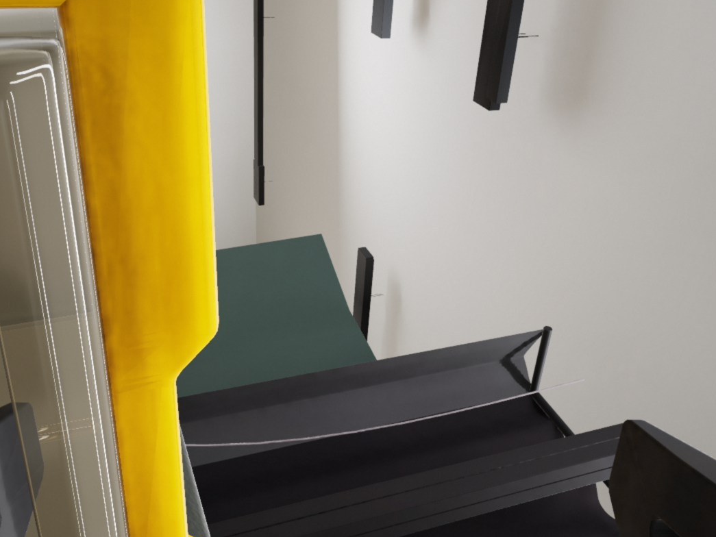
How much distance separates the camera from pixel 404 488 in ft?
5.09

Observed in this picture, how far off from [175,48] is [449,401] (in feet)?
6.56

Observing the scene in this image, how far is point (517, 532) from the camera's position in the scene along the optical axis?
1816 mm

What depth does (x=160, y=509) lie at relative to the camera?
5.58 inches

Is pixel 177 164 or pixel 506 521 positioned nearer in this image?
pixel 177 164

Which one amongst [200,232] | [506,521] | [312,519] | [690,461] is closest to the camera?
[690,461]

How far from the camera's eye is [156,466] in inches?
5.38

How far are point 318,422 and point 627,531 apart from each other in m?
1.85

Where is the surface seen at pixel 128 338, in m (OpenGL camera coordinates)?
(-0.039, -0.012, -0.124)

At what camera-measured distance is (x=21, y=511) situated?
0.11 m

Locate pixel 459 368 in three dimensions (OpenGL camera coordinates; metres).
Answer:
(0.281, -0.277, -2.074)

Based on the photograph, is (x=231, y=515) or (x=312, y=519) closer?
(x=312, y=519)

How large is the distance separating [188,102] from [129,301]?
1.36 inches

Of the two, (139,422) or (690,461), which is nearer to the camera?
(690,461)

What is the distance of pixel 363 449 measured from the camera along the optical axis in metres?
1.91

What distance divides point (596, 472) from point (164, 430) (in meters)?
1.72

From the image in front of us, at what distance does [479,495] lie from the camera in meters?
1.57

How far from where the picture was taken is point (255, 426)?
1.86m

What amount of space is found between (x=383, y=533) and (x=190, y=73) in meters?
1.52

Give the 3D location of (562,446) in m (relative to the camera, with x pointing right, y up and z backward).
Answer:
(0.461, -0.403, -1.693)

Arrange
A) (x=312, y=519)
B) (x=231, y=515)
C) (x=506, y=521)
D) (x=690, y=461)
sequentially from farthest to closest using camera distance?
(x=506, y=521) → (x=231, y=515) → (x=312, y=519) → (x=690, y=461)

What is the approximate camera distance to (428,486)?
1568 mm

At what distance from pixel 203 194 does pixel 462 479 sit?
1.56 m
